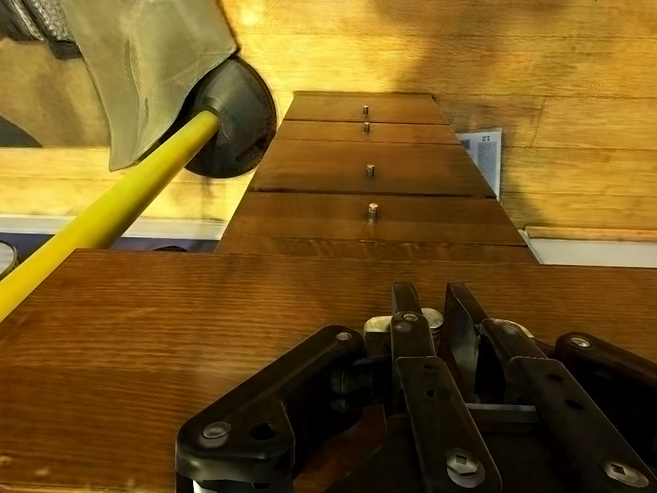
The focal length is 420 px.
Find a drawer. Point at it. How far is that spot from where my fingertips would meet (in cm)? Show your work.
Where the fingertips would meet: pixel (427, 303), depth ≈ 16.9 cm
Drawer: pixel (357, 110), depth ≈ 95.6 cm
Ahead = object depth − fingertip depth = 95.6 − 16.9 = 78.7 cm
Right of the fingertips ≈ 2.6 cm
Down from the fingertips ≈ -33.6 cm
Straight-line distance = √(ahead² + right² + down²) = √(78.7² + 2.6² + (-33.6)²) = 85.6 cm
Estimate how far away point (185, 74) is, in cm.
98.1
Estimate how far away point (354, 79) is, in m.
1.085
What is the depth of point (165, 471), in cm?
12.2
